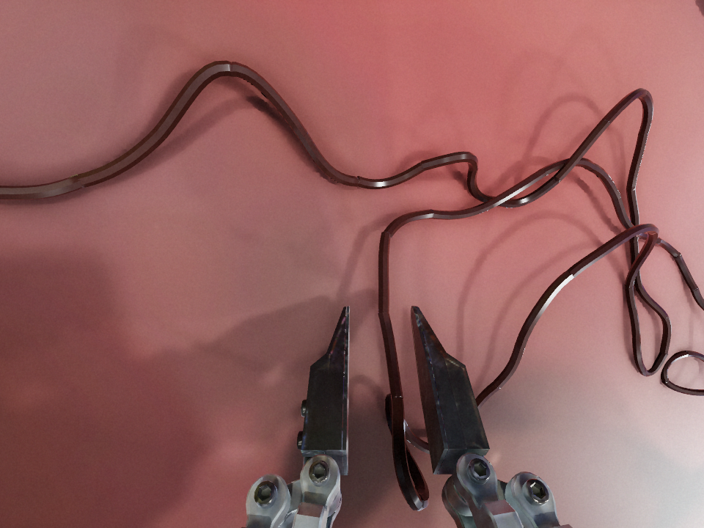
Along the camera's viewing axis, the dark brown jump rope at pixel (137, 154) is 4.4 inches out.
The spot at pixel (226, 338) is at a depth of 5.3 inches.
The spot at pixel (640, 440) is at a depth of 9.5 inches.
